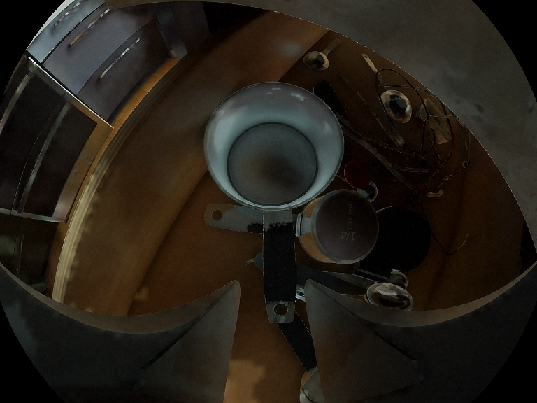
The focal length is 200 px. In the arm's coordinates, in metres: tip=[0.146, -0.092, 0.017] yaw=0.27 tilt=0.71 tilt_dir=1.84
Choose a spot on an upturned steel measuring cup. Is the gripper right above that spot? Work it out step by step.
Upturned steel measuring cup: at (350, 232)
Spot straight below the gripper: (271, 274)
Offset right in the image ≈ 0.048 m
Offset up in the image ≈ 0.030 m
Image right, in the arm's axes = (cos(yaw), sin(yaw)) = (cos(0.27), sin(0.27)) = (0.964, 0.267)
Image up, in the arm's axes = (-sin(yaw), cos(yaw)) = (-0.267, 0.964)
Move = offset right · image right + offset up · image up = 0.048 · (0.964, 0.267) + 0.030 · (-0.267, 0.964) = (0.038, 0.042) m
New position = tip + move = (0.146, -0.092) + (0.038, 0.042) = (0.184, -0.050) m
Distance to move = √(0.038² + 0.042²) = 0.057 m
Lined up (within 0.02 m)? 0.057 ≥ 0.02, so no
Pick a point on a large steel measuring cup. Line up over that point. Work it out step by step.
Large steel measuring cup: at (282, 157)
Spot straight below the gripper: (271, 274)
Offset right in the image ≈ 0.010 m
Offset up in the image ≈ 0.091 m
Image right, in the arm's axes = (cos(yaw), sin(yaw)) = (cos(0.27), sin(0.27)) = (0.964, 0.267)
Image up, in the arm's axes = (-sin(yaw), cos(yaw)) = (-0.267, 0.964)
Move = offset right · image right + offset up · image up = 0.010 · (0.964, 0.267) + 0.091 · (-0.267, 0.964) = (-0.015, 0.090) m
New position = tip + move = (0.146, -0.092) + (-0.015, 0.090) = (0.131, -0.002) m
Distance to move = √((-0.015)² + 0.090²) = 0.091 m
Lined up before the move (within 0.02 m)? 0.091 ≥ 0.02, so no
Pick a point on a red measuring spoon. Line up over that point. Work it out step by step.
Red measuring spoon: at (355, 173)
Spot straight below the gripper: (271, 274)
Offset right in the image ≈ 0.070 m
Offset up in the image ≈ 0.078 m
Image right, in the arm's axes = (cos(yaw), sin(yaw)) = (cos(0.27), sin(0.27)) = (0.964, 0.267)
Image up, in the arm's axes = (-sin(yaw), cos(yaw)) = (-0.267, 0.964)
Move = offset right · image right + offset up · image up = 0.070 · (0.964, 0.267) + 0.078 · (-0.267, 0.964) = (0.047, 0.094) m
New position = tip + move = (0.146, -0.092) + (0.047, 0.094) = (0.193, 0.002) m
Distance to move = √(0.047² + 0.094²) = 0.105 m
Lined up before the move (within 0.02 m)? 0.105 ≥ 0.02, so no
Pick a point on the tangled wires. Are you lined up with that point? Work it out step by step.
Tangled wires: at (422, 189)
Spot straight below the gripper: (271, 274)
Offset right in the image ≈ 0.129 m
Offset up in the image ≈ 0.063 m
Image right, in the arm's axes = (cos(yaw), sin(yaw)) = (cos(0.27), sin(0.27)) = (0.964, 0.267)
Image up, in the arm's axes = (-sin(yaw), cos(yaw)) = (-0.267, 0.964)
Move = offset right · image right + offset up · image up = 0.129 · (0.964, 0.267) + 0.063 · (-0.267, 0.964) = (0.108, 0.095) m
New position = tip + move = (0.146, -0.092) + (0.108, 0.095) = (0.254, 0.003) m
Distance to move = √(0.108² + 0.095²) = 0.144 m
Lined up (within 0.02 m)? 0.144 ≥ 0.02, so no
